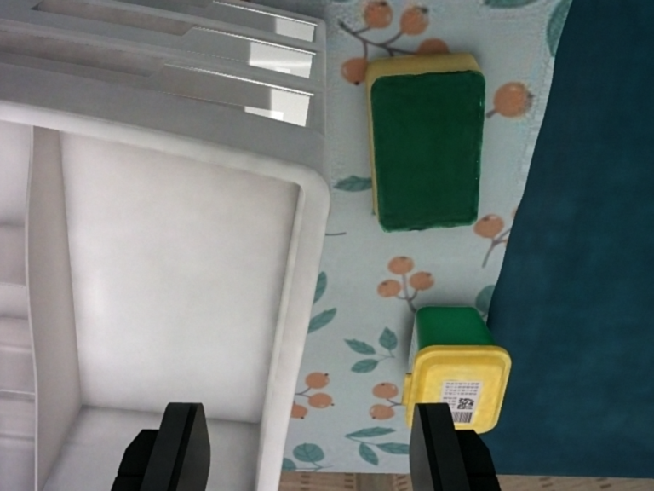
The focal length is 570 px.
[INFO] measured distance the white divided tray near 49,366 to the spot at pixel 442,424: 16.1 cm
[INFO] measured distance the spot at pixel 432,77 to the spot at pixel 548,110: 9.8 cm
[INFO] measured distance the spot at pixel 255,415 to the spot at pixel 100,191: 12.8 cm
